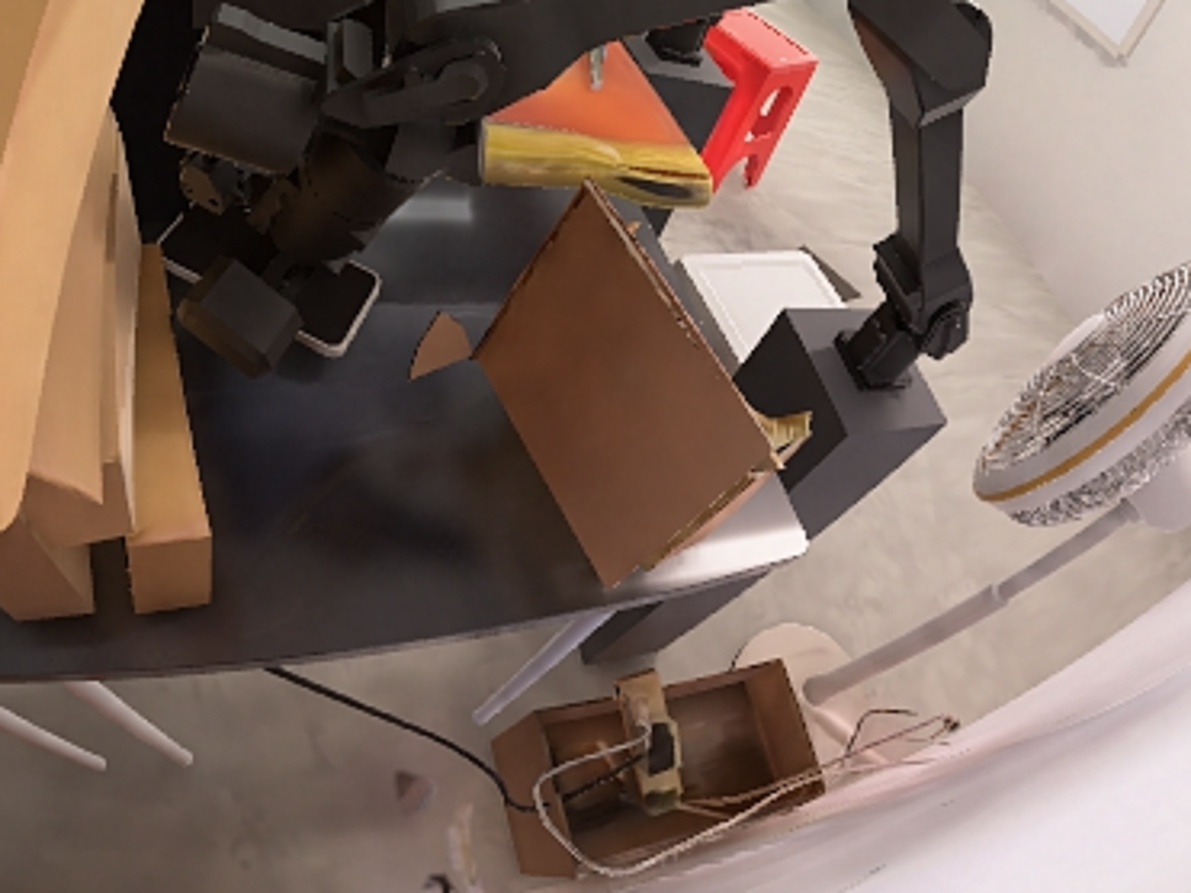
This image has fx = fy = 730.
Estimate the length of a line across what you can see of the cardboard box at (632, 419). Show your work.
Physical size ≈ 17.2 cm
Edge pixels: (513, 289), (724, 520)
Size in pixels = √((724 - 513)² + (520 - 289)²) = 313 px
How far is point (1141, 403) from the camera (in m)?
0.445
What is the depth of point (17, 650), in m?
0.308
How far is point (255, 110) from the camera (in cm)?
28.3
